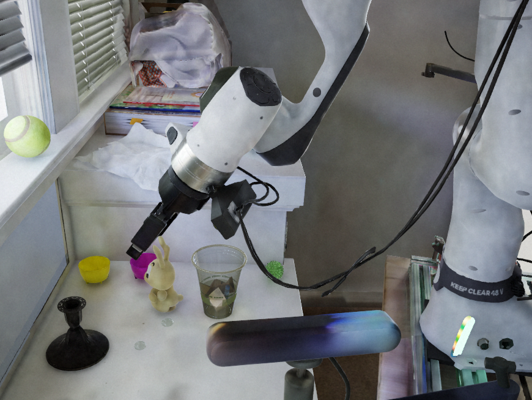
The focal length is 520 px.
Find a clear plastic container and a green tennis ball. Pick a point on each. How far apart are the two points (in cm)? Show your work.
Clear plastic container: at (220, 267), depth ≈ 96.0 cm
Green tennis ball: at (32, 143), depth ≈ 77.4 cm
Offset in the image plane ≈ 32.9 cm
Depth offset = 96.0 - 77.4 = 18.6 cm
Total distance = √(offset in the image plane² + depth offset²) = √(32.9² + 18.6²) = 37.8 cm
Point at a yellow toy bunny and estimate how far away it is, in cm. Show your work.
Position in the image: (164, 296)
Opposite edges: (144, 279), (174, 271)
Size in pixels = √((174 - 144)² + (279 - 271)²) = 31 px
Real size ≈ 5.4 cm
Distance = focal length × real size / size in pixels = 520 × 5.4 / 31 = 90.6 cm
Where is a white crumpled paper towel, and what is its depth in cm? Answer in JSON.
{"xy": [141, 151], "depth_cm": 107.1}
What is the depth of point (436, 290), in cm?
87.7
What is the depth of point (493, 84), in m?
0.619
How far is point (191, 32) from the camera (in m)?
1.230
